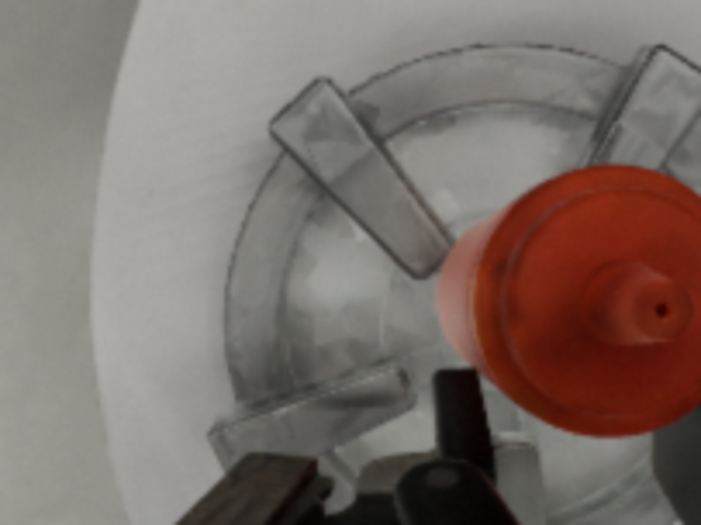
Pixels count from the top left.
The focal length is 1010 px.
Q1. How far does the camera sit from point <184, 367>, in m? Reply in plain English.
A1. The distance from the camera to point <184, 367> is 0.253 meters.

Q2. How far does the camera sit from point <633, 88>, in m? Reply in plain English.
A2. The distance from the camera to point <633, 88> is 0.215 meters.

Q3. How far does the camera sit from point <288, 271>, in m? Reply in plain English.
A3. The distance from the camera to point <288, 271> is 0.242 meters.

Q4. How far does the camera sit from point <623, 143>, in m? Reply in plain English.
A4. The distance from the camera to point <623, 143> is 0.216 meters.

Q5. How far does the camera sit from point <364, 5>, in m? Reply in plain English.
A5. The distance from the camera to point <364, 5> is 0.239 meters.

